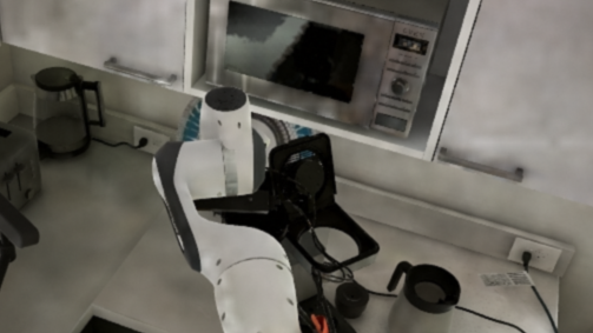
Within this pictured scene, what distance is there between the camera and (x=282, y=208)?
1488 millimetres

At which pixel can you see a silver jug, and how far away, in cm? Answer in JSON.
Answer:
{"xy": [429, 331], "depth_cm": 170.8}

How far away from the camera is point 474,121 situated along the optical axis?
4.806ft

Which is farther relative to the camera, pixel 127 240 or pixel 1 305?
pixel 127 240

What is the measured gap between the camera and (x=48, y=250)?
1875mm

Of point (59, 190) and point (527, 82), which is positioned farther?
point (59, 190)

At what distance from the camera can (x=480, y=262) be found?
2050 millimetres

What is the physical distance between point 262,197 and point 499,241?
3.354 feet

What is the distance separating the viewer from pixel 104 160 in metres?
2.210

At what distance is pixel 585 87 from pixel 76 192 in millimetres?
1408

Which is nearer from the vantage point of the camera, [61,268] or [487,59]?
[487,59]

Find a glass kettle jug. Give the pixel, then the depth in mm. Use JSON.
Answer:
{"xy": [63, 84], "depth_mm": 2079}

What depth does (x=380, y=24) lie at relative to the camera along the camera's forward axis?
55.83 inches

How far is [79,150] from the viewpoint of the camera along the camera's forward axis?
220.4 cm

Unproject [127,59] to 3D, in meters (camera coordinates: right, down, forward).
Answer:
(-0.393, -0.250, 1.644)

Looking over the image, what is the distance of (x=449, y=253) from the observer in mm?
2066

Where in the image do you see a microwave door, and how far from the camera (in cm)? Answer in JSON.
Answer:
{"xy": [276, 45], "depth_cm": 151.5}

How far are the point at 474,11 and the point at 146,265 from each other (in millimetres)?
1060

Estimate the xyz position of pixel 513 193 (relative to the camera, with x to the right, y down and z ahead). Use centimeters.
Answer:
(59.2, 7.5, 197.2)

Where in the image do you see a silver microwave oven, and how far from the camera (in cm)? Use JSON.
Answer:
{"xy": [410, 66], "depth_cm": 145.0}

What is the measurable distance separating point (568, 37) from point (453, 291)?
0.688 m
